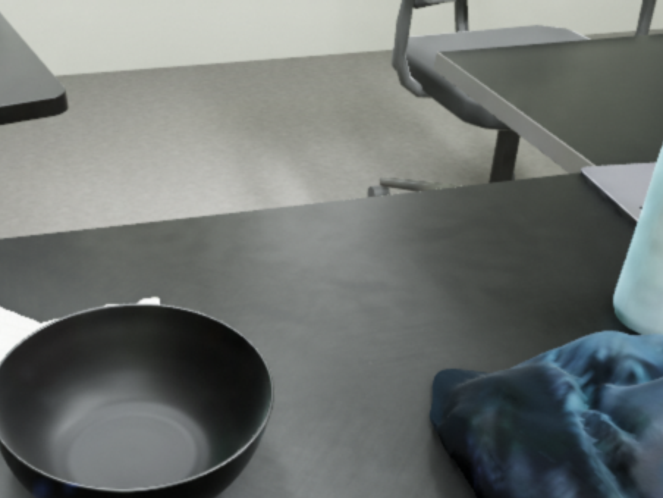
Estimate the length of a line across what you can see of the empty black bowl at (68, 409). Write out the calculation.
True span ≈ 17.2 cm
Edge pixels: (3, 456), (269, 367)
Span in the image = √((269 − 3)² + (456 − 367)²) = 280 px
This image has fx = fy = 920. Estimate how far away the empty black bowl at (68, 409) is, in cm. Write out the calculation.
Depth = focal length × true span / span in the image = 920 × 17.2 / 280 = 56.5 cm
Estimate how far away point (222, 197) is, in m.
2.465
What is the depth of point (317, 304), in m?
0.739
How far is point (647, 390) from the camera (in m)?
0.491
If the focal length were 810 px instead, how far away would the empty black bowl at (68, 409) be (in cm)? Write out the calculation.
Depth = focal length × true span / span in the image = 810 × 17.2 / 280 = 49.8 cm
